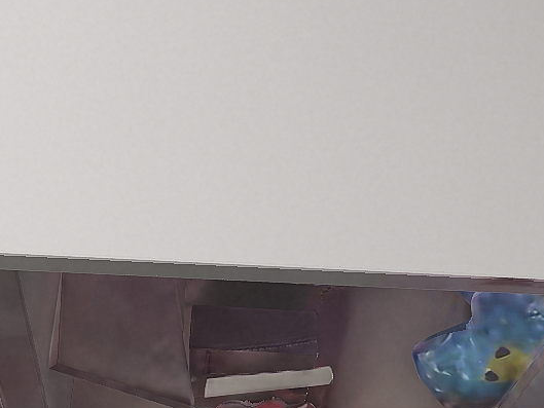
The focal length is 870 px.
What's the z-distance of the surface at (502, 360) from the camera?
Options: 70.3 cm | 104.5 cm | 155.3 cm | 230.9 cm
70.3 cm
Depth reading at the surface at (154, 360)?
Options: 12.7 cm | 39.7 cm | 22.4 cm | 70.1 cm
70.1 cm
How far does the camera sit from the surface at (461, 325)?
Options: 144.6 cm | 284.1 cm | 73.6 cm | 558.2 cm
73.6 cm
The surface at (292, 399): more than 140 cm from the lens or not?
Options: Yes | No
No
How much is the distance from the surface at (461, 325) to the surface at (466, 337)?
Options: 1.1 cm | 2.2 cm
2.2 cm
